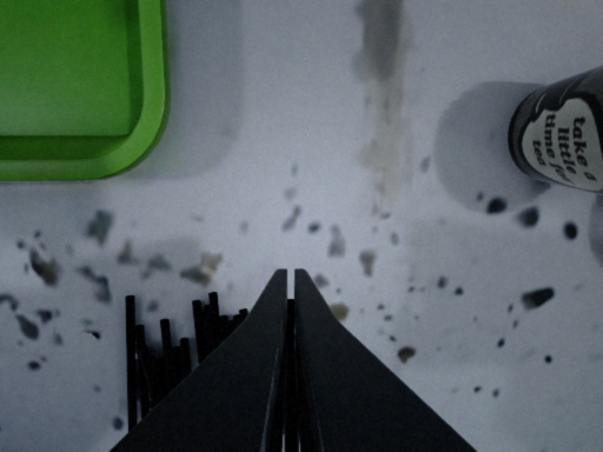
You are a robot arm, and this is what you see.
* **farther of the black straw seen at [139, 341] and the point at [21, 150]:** the black straw seen at [139, 341]
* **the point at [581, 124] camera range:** 166 millimetres
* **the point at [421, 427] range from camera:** 52 millimetres
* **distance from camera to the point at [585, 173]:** 172 millimetres
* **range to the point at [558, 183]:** 202 millimetres
